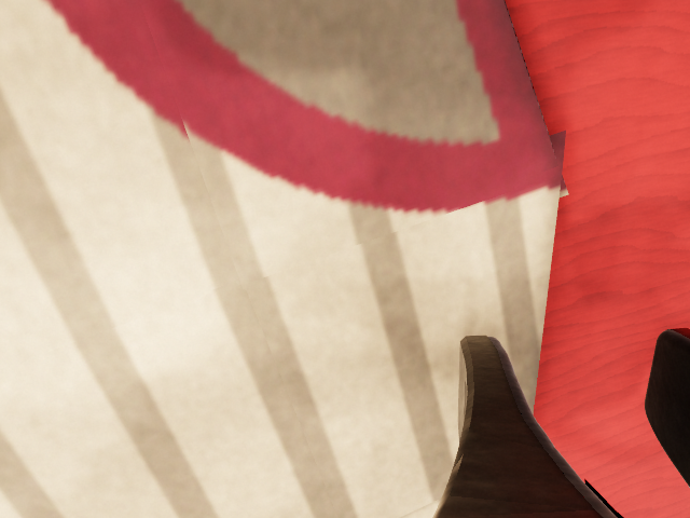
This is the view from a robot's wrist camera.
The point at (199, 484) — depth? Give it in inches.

4.8 in.

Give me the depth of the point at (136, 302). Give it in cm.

10.4 cm.

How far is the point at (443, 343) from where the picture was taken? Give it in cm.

12.6 cm.

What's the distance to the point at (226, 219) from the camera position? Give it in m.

0.102 m.

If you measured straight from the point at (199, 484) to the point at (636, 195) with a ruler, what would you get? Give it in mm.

114 mm.

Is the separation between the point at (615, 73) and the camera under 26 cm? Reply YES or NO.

YES.

